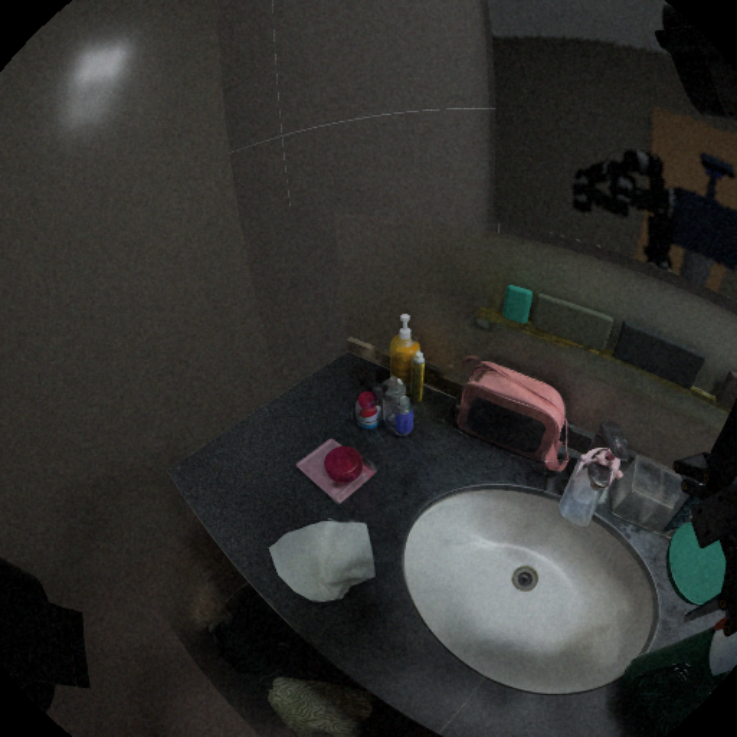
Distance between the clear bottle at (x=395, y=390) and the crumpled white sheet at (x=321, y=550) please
13.4 inches
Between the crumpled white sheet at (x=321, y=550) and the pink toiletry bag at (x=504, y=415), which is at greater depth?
the pink toiletry bag
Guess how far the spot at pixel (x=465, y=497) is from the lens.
24.0 inches
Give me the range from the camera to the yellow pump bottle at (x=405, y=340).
28.3 inches
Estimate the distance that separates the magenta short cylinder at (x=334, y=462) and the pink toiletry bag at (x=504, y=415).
13.2 inches
